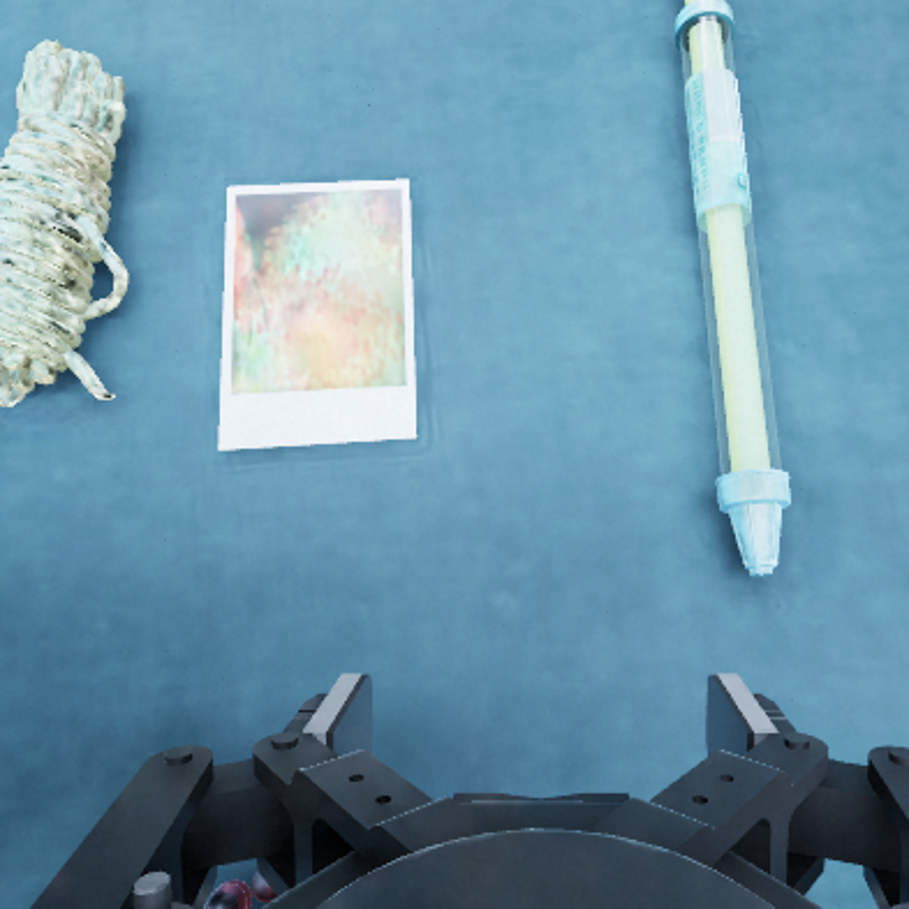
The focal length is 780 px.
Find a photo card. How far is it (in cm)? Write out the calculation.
Location: (327, 292)
Opposite edges: (222, 317), (413, 312)
Apparent span = √((413 - 222)² + (317 - 312)²) = 191 px
Real span ≈ 9.1 cm
Depth = focal length · real span / apparent span = 780 · 9.1 / 191 = 37.2 cm
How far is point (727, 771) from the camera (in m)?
0.132
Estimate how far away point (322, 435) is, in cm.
36.0
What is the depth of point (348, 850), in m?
0.135
